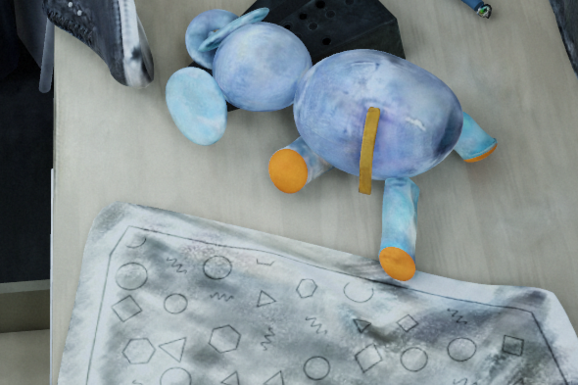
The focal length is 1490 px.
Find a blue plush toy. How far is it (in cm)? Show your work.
Position in the image: (363, 136)
Endpoints: (276, 187), (369, 50)
Apparent size = sqrt((369 - 276)^2 + (187 - 50)^2) = 166 px
Physical size: about 15.2 cm
Distance = focal length * physical size / apparent size = 1490 * 15.2 / 166 = 136.4 cm
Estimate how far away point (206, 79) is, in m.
1.323
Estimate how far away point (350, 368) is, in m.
1.229
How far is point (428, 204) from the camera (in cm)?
134.1
